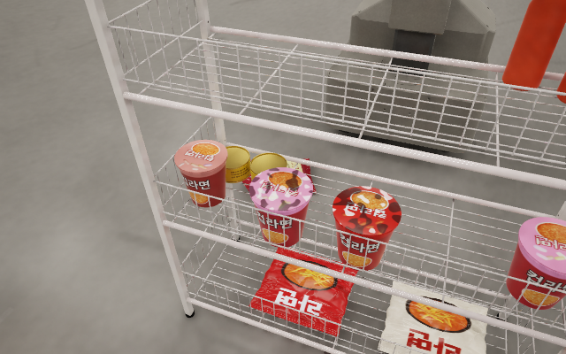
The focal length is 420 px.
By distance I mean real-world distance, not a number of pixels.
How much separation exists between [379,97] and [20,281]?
1.139 meters

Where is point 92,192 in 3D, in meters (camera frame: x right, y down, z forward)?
(-0.602, 0.049, 1.317)

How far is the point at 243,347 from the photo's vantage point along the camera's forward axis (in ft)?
3.022

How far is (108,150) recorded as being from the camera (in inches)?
58.40

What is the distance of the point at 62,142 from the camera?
1529 millimetres

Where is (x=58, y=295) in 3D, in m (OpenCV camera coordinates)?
(-0.555, 0.292, 1.031)

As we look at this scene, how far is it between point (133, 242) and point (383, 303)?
687 millimetres

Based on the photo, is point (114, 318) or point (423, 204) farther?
point (423, 204)

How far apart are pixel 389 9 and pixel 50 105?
1391mm

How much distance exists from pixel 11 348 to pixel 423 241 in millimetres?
1033

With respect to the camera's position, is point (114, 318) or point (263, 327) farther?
point (114, 318)

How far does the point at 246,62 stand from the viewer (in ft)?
6.605

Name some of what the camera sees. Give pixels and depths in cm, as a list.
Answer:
- noodle cup (210, 174): 73.8 cm
- white wire rack (129, 115): 61.4 cm

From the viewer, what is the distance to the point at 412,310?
869mm

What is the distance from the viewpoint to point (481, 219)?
1.202 meters

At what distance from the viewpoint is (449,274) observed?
106.0cm

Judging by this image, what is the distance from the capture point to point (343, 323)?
0.961 m

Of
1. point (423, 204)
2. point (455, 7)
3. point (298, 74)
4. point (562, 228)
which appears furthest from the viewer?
point (298, 74)
